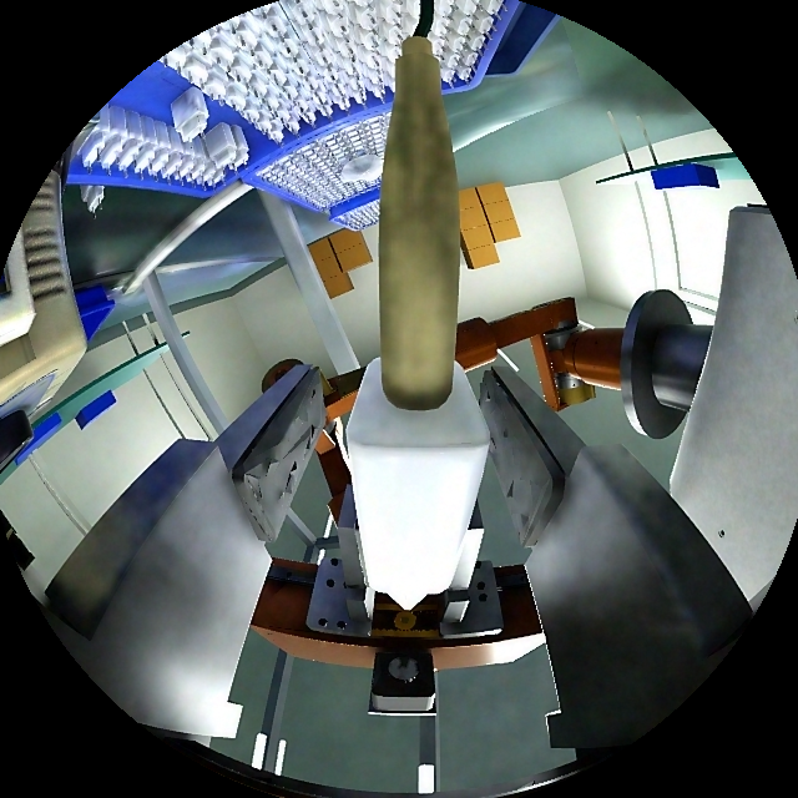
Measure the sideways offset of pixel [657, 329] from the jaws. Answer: right 0.257 m
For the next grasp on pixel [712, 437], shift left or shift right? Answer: right
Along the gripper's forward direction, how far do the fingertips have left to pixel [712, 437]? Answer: 0.034 m
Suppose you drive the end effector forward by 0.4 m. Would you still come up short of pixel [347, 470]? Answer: no
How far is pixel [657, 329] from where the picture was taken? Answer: 0.200 m
